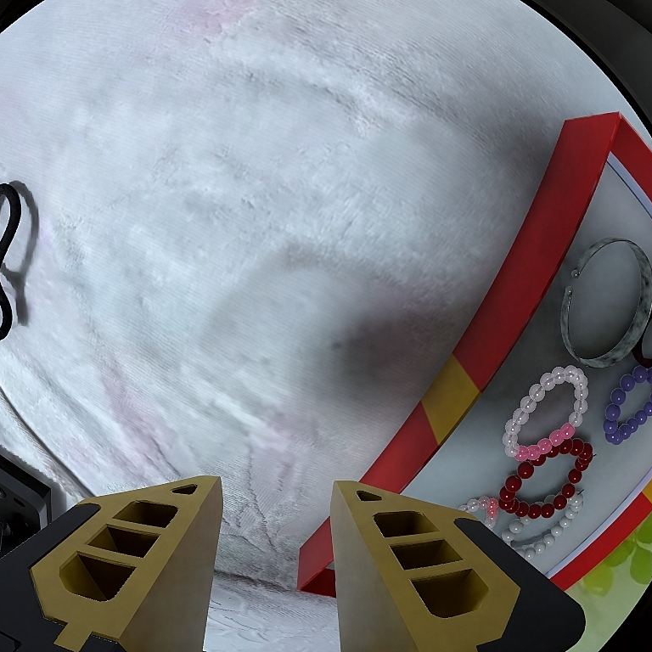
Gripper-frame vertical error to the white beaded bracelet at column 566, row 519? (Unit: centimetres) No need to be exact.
It's 12 centimetres down.
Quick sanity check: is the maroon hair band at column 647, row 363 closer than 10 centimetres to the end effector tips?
No.
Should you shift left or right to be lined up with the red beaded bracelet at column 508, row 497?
Right.
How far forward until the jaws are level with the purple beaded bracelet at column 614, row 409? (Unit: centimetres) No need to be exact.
Around 4 centimetres to go.
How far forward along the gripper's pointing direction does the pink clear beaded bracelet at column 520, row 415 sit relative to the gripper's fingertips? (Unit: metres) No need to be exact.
About 0.05 metres.
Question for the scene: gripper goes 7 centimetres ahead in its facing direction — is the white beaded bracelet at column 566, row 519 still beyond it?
No.
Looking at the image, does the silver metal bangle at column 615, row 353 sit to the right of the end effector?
Yes.
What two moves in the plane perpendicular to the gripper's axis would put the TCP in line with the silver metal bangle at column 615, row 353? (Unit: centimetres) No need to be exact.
Go 17 centimetres right and 2 centimetres up.
